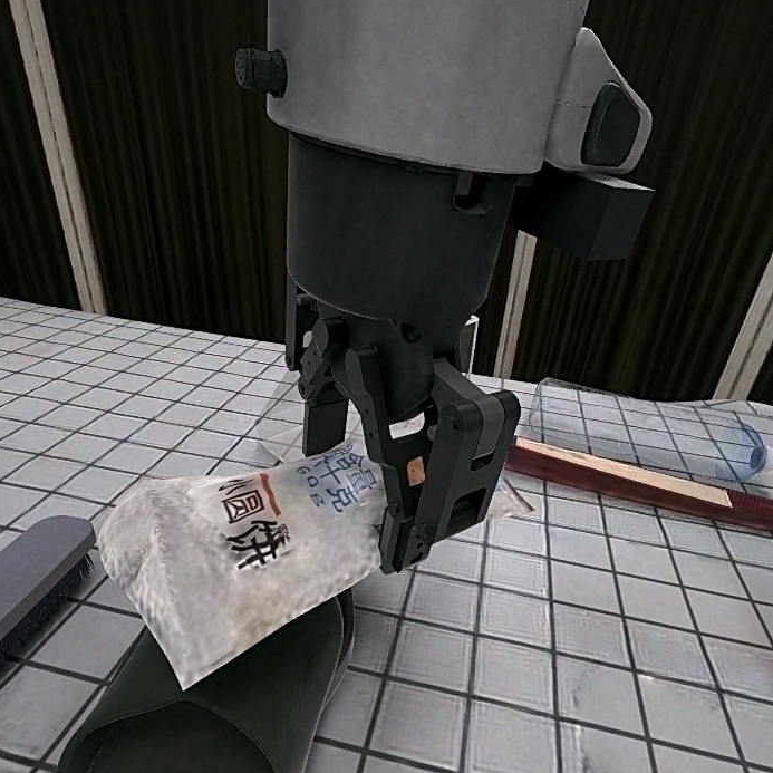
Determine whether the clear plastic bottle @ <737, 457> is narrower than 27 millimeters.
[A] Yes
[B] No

[B] No

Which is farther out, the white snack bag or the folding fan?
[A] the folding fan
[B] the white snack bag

[A] the folding fan

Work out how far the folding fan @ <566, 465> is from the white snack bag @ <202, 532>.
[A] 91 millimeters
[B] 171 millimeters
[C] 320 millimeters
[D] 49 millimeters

[C] 320 millimeters

